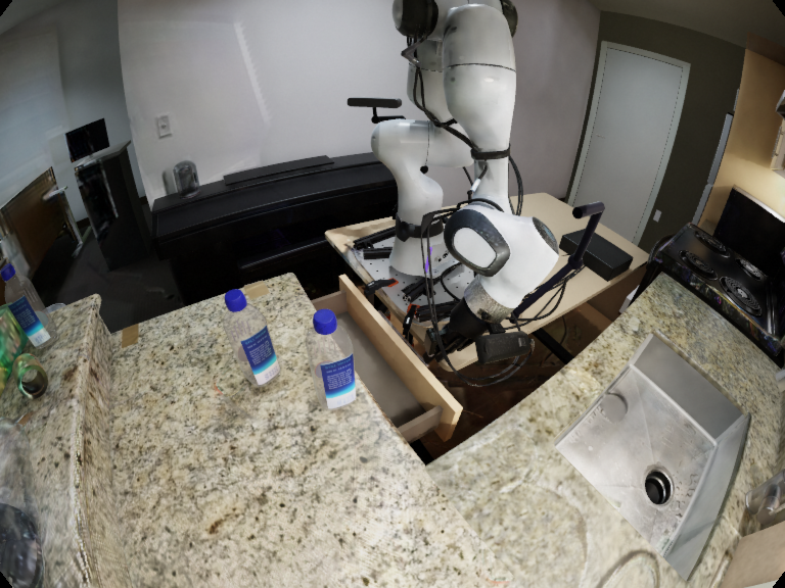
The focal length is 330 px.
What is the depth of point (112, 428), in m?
0.407
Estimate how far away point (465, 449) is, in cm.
45.5
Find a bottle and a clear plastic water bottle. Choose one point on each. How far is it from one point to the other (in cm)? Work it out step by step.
Bottle: pixel (327, 350), depth: about 41.9 cm
Clear plastic water bottle: pixel (18, 296), depth: about 30.9 cm
Gap across the image: about 57.1 cm
Depth gap = 41.9 - 30.9 = 11.0 cm
Distance = sqrt(gap across the image^2 + depth gap^2) = sqrt(57.1^2 + 11.0^2) = 58.1 cm
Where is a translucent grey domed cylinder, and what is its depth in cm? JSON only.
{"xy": [185, 174], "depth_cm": 127.4}
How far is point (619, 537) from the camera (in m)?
0.313
